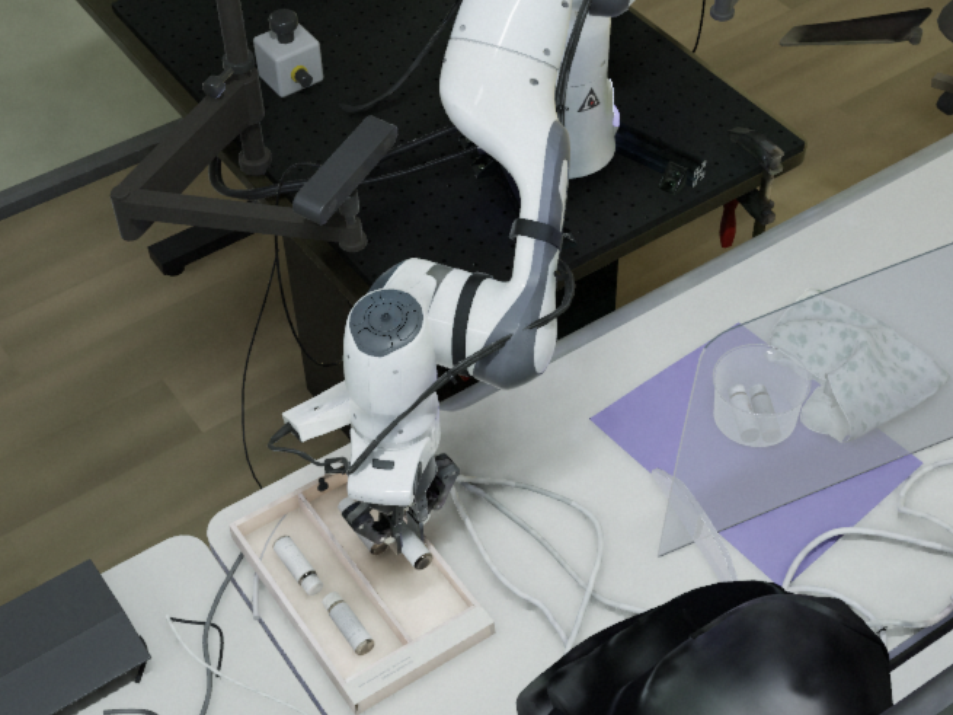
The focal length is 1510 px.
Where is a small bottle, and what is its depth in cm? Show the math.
Pixel: (306, 570)
Edge pixels: (277, 538), (317, 592)
Size in the image = √((317 - 277)² + (592 - 538)²) = 67 px
True size ≈ 8.0 cm
Depth = focal length × true size / size in the image = 1510 × 8.0 / 67 = 180.3 cm
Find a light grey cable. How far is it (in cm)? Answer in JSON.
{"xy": [811, 587], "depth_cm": 168.7}
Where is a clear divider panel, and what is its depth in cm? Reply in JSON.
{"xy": [902, 335], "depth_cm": 158.9}
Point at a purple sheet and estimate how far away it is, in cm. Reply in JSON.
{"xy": [835, 506], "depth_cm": 176.8}
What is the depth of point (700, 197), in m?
2.067
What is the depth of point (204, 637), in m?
1.669
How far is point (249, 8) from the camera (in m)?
2.382
